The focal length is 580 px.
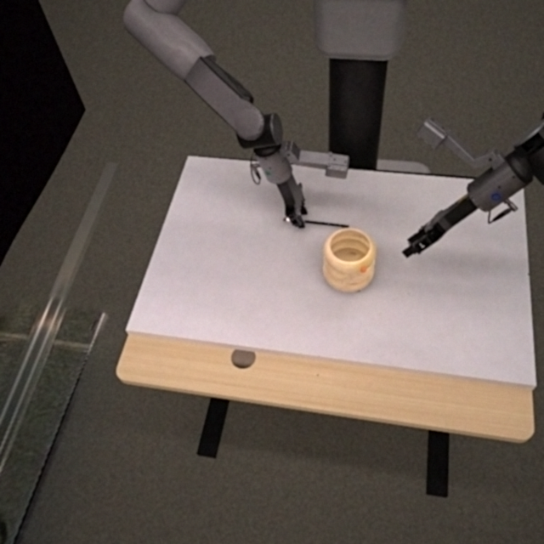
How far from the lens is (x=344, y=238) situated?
1.195m

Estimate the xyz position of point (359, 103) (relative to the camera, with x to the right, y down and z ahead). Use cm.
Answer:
(19.7, -37.7, 129.8)

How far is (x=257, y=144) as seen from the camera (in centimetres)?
109.2

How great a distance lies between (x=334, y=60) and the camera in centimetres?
124.2

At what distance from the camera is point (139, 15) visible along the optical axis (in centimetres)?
110.8

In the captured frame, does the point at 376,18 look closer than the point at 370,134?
Yes

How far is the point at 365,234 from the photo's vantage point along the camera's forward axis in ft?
3.798

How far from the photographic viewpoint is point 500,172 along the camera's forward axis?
0.894 metres

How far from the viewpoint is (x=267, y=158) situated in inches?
44.14

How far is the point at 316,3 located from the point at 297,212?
1.336 feet

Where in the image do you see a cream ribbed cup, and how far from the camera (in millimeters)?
(348, 253), 1247 millimeters

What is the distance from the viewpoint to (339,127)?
1.377m

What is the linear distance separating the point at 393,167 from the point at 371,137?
1.646 feet

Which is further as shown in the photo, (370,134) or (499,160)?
(370,134)

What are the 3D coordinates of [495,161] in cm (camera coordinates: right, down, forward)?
(34.6, -17.0, 89.8)

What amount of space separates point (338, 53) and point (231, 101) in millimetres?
283

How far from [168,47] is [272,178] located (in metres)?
0.315

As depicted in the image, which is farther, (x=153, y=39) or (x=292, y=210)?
(x=292, y=210)
